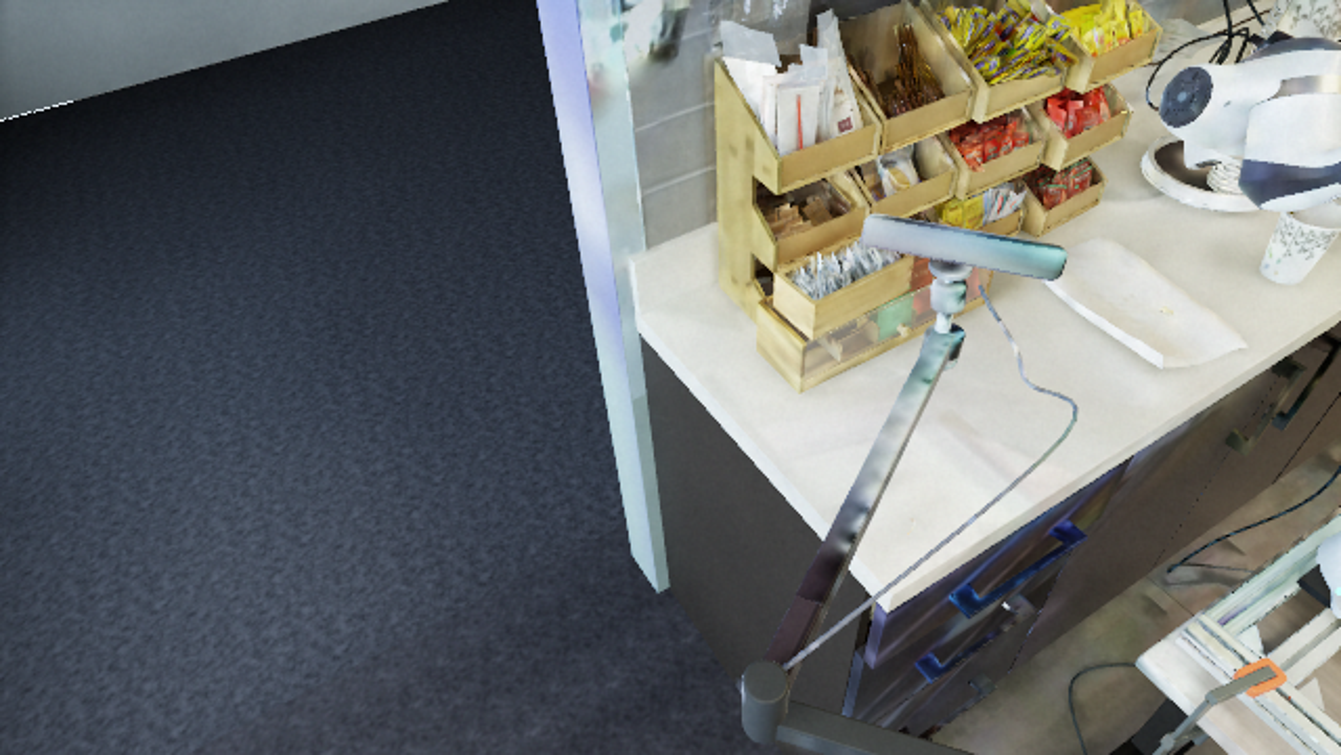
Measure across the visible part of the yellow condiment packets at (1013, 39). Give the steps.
True span ~ 15.1 cm
Endpoints: (961, 47), (1070, 32)
Apparent span = sqrt((1070 - 961)**2 + (47 - 32)**2) = 110 px
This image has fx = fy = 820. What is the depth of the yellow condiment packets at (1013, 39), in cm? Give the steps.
Depth = focal length * true span / apparent span = 820 * 15.1 / 110 = 112.6 cm
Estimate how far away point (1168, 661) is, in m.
0.999
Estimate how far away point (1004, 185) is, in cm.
135.6
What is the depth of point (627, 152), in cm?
113.4
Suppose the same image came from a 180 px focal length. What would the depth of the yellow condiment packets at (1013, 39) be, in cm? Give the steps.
Depth = focal length * true span / apparent span = 180 * 15.1 / 110 = 24.7 cm
